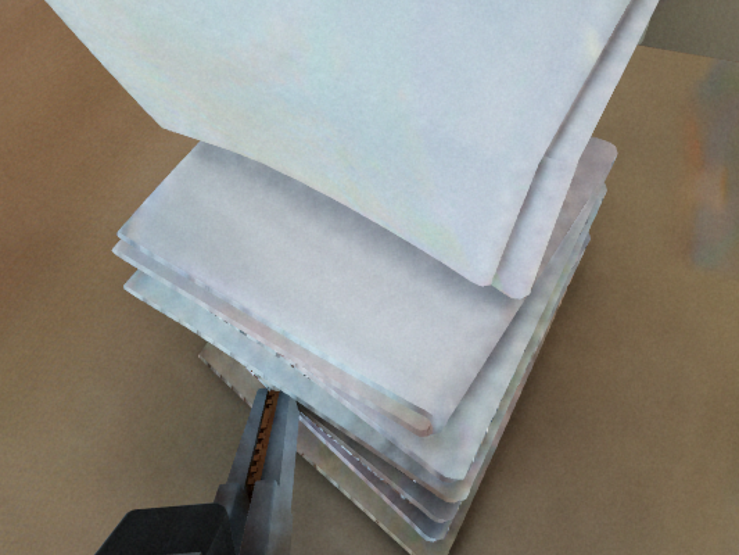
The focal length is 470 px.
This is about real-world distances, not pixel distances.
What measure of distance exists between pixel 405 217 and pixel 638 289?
0.543 ft

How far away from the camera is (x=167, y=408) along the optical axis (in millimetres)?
249

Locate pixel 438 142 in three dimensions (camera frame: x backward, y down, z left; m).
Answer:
(-0.093, -0.027, -0.014)

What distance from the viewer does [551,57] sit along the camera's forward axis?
7.3 centimetres

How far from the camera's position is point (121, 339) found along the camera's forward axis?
10.67 inches

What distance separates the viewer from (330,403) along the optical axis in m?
0.18

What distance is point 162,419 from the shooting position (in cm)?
24.7

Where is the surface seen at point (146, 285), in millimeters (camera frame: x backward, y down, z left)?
(-211, 2, 95)

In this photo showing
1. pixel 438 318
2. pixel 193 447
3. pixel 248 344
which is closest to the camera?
pixel 438 318

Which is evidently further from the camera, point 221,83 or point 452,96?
point 221,83

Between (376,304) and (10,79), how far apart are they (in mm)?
422

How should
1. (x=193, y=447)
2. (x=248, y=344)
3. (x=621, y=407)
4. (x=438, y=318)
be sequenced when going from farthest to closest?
(x=193, y=447), (x=621, y=407), (x=248, y=344), (x=438, y=318)

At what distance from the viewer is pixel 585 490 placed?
20.3 cm

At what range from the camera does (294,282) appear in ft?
0.55

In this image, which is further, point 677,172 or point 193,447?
point 677,172

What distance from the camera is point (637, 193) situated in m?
0.26

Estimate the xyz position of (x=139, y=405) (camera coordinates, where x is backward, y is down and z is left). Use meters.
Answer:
(-0.252, 0.063, 0.114)

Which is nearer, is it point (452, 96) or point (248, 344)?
point (452, 96)

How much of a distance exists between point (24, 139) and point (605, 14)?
420 millimetres

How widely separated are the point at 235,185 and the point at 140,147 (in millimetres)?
195

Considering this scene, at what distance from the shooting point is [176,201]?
18.5cm

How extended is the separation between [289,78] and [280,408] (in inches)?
4.72

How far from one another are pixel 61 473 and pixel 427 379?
0.651ft
